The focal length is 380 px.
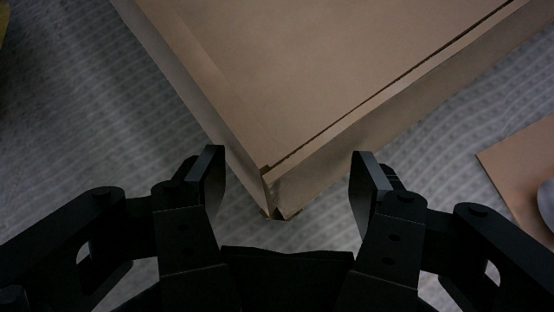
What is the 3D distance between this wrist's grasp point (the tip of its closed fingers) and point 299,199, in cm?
3.5

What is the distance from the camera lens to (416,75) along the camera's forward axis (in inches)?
4.41

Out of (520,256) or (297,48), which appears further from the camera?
(297,48)

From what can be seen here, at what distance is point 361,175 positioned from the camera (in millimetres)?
134

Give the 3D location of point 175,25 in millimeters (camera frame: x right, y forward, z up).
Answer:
(-32, 119, 41)

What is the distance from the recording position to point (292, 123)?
110 millimetres

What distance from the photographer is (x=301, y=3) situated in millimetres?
119

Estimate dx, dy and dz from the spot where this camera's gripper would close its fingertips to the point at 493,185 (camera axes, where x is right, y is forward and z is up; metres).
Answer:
(0.139, 0.096, -0.013)

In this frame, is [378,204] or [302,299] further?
[378,204]

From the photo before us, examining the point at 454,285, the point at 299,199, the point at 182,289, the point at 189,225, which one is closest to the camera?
the point at 182,289

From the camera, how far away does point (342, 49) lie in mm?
115

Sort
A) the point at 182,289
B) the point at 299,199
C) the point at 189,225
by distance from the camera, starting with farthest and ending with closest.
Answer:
the point at 299,199
the point at 189,225
the point at 182,289

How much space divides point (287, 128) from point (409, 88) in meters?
0.040

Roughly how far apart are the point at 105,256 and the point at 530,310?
0.106m

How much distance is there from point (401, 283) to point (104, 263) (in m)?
0.082

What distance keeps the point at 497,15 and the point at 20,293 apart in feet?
0.466

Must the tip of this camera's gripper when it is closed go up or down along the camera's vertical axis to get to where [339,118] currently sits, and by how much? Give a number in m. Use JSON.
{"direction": "up", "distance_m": 0.018}

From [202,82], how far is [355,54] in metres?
0.047

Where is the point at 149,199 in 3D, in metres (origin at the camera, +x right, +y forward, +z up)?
(-0.039, 0.115, -0.013)

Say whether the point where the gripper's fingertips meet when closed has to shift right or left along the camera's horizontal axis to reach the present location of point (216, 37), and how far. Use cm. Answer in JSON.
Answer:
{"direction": "left", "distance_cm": 2.3}

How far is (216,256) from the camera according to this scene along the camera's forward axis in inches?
2.92

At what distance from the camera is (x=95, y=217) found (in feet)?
0.313

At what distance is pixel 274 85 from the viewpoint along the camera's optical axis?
0.371ft

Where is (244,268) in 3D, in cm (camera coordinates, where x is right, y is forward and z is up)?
(-0.7, 8.0, -2.4)

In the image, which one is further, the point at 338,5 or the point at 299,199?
the point at 299,199

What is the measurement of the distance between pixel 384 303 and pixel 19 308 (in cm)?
6.6

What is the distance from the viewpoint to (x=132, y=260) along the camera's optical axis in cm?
11.4
